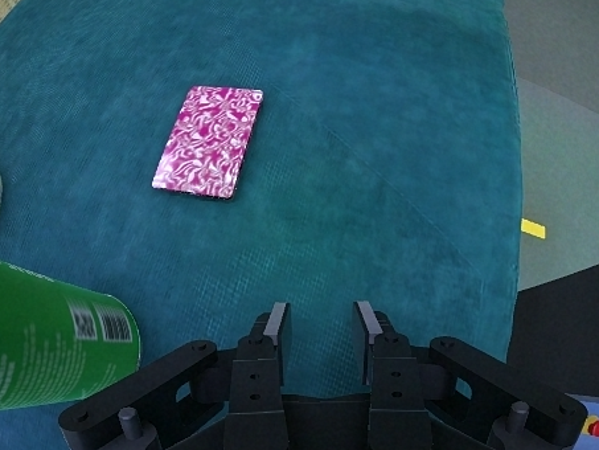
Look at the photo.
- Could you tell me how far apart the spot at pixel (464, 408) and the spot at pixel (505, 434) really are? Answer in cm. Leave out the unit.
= 3.1
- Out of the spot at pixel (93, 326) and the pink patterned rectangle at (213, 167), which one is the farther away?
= pink patterned rectangle at (213, 167)
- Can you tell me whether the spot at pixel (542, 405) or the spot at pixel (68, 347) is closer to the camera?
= spot at pixel (542, 405)
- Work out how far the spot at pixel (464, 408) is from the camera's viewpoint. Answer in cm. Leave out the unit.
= 9.3
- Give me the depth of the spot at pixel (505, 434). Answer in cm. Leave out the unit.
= 6.4
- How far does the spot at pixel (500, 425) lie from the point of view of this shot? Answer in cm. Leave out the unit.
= 6.8
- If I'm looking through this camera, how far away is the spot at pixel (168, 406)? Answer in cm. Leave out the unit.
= 8.4
